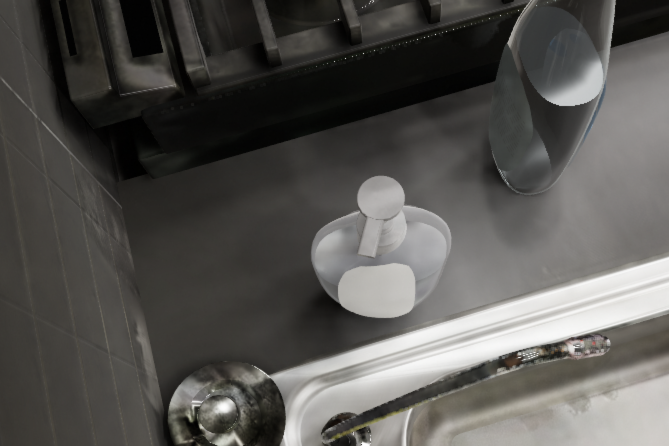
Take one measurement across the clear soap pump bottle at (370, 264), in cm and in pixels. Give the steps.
Real size: about 8.6 cm
Edge pixels: (315, 270), (447, 256)
Apparent size = sqrt((447 - 315)^2 + (270 - 256)^2) = 133 px
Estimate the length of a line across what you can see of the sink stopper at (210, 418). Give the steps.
Real size: about 8.3 cm
Edge pixels: (168, 418), (285, 418)
Apparent size = 285 - 168 = 117 px
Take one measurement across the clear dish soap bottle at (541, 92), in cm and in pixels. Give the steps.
Real size: about 7.8 cm
Edge pixels: (494, 85), (601, 102)
Apparent size = sqrt((601 - 494)^2 + (102 - 85)^2) = 108 px
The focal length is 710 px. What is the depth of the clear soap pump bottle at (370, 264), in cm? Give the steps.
Distance from the camera = focal length * real size / apparent size = 710 * 8.6 / 133 = 45.9 cm
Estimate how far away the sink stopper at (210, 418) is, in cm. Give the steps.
Distance from the camera = focal length * real size / apparent size = 710 * 8.3 / 117 = 50.4 cm
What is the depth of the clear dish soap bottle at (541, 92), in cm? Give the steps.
Distance from the camera = focal length * real size / apparent size = 710 * 7.8 / 108 = 51.3 cm
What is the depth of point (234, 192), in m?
0.573
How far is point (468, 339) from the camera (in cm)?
52.8
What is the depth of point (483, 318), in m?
0.530
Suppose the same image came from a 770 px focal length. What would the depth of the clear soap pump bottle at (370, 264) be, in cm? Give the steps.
Distance from the camera = focal length * real size / apparent size = 770 * 8.6 / 133 = 49.8 cm
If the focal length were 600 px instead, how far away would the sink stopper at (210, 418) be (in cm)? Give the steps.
Distance from the camera = focal length * real size / apparent size = 600 * 8.3 / 117 = 42.6 cm
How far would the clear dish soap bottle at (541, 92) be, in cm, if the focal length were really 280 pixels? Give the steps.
Distance from the camera = focal length * real size / apparent size = 280 * 7.8 / 108 = 20.2 cm
